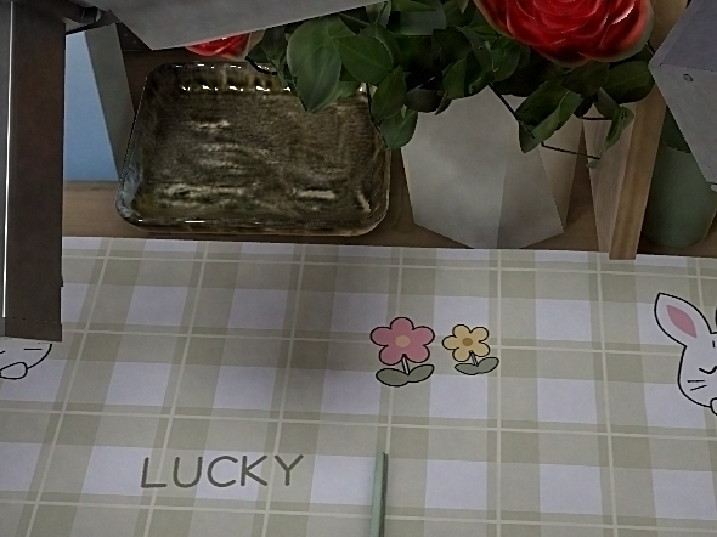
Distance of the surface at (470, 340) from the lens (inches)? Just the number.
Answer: 31.3
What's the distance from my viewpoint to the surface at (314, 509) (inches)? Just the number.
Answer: 28.4
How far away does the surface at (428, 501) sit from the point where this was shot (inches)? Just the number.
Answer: 28.5
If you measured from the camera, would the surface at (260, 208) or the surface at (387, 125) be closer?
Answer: surface at (387, 125)
